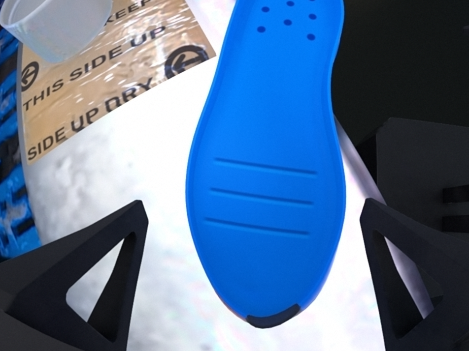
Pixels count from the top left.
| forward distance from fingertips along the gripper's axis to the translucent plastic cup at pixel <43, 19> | 7.3 cm |
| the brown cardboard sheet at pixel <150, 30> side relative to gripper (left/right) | left |
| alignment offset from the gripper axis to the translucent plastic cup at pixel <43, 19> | left 15.1 cm, up 9.6 cm |
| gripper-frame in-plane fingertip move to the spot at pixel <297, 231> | right 2.4 cm, down 2.8 cm |
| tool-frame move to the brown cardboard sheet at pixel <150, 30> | left 8.1 cm, up 7.2 cm, forward 11.8 cm |
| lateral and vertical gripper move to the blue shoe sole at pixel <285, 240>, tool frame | right 1.7 cm, down 3.1 cm |
